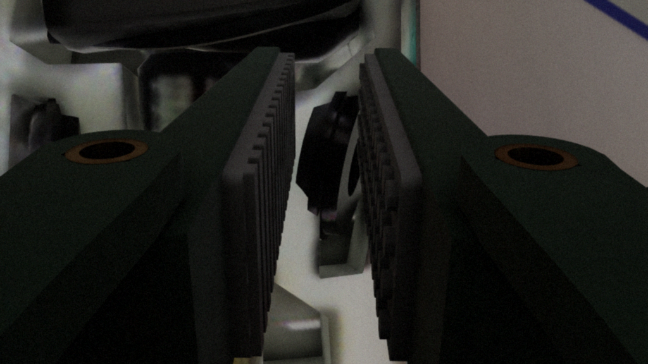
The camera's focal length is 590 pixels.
> How much must you move, and which ways, to put your fingers on point column 603, row 146?
Right 8.5 cm, down 2.7 cm and forward 5.8 cm.
> How much must you move, and which ways, to put your fingers on point column 357, row 187?
Right 0.8 cm, down 2.9 cm and forward 2.7 cm.
> How much must you move, and which ways, to put your fingers on point column 590, row 9?
Right 8.2 cm, up 1.2 cm and forward 7.6 cm.
